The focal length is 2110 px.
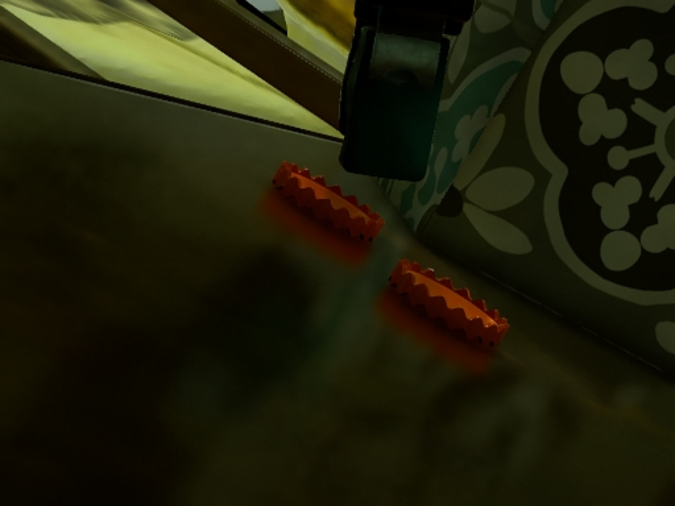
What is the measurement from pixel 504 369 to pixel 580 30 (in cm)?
13.9

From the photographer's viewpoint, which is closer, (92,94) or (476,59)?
(92,94)

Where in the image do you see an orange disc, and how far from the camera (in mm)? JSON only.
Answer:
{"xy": [324, 198], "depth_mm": 553}

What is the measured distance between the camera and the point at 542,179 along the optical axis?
0.619 m

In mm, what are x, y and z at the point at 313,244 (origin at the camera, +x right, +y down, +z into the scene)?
(-6, -2, 520)

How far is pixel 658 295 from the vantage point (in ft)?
2.083

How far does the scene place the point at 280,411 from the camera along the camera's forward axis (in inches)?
14.11

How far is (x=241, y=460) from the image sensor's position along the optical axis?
12.61 inches

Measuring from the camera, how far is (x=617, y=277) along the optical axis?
24.85 inches

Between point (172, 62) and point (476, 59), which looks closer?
point (476, 59)

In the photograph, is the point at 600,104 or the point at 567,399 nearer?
the point at 567,399

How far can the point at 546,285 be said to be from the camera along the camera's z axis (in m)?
0.629

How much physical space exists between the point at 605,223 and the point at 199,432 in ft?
1.056

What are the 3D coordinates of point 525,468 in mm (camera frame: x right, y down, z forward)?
(37, 43, 422)

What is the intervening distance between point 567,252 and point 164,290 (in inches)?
10.04

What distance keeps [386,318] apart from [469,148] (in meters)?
0.140

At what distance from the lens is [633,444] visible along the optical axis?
51.0 cm

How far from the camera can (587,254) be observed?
62.8 cm
